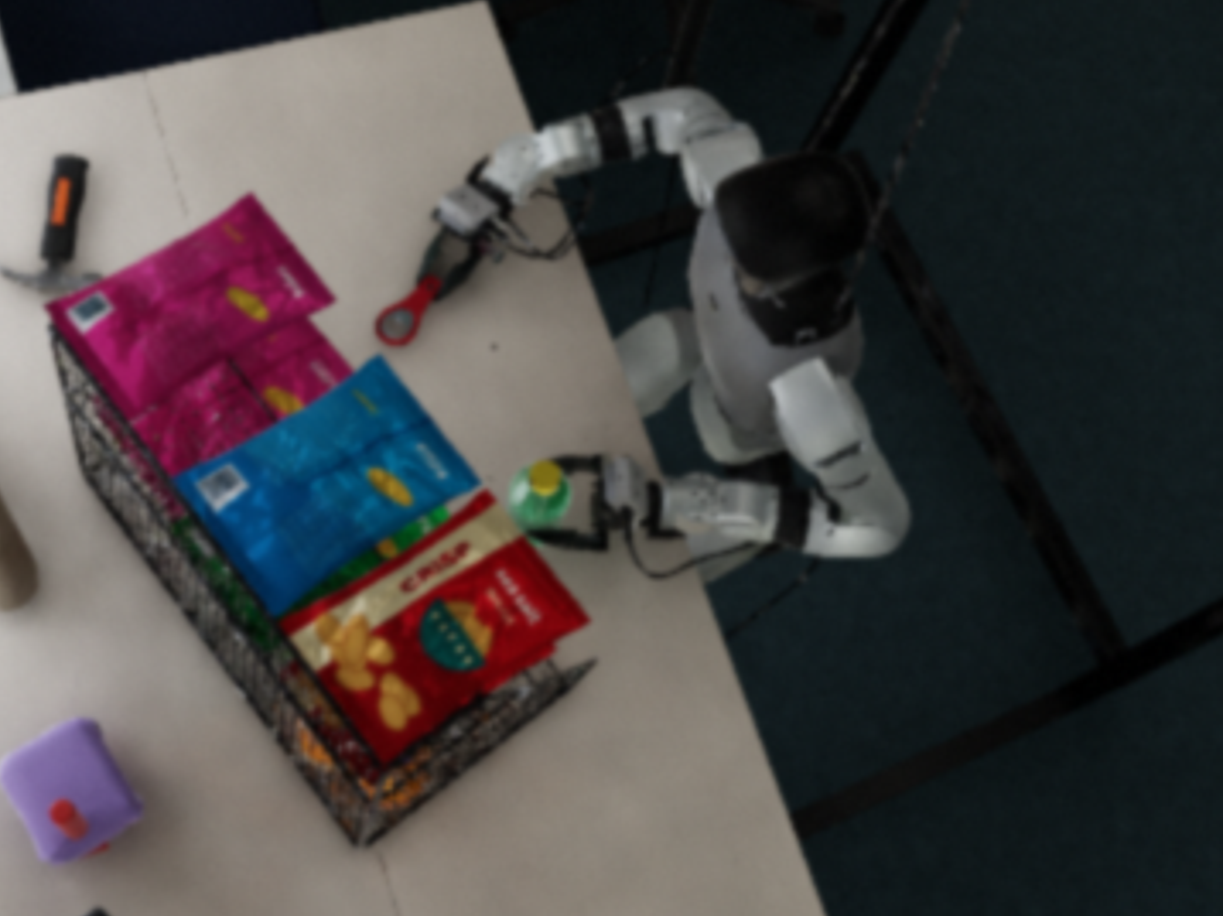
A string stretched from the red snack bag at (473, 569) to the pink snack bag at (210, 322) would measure 31 centimeters.
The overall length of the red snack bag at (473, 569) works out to 21 centimeters.
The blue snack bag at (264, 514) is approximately 14 centimeters in width.
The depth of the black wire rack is 159 centimeters.
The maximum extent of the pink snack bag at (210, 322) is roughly 21 centimeters.
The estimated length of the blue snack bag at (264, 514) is 21 centimeters.
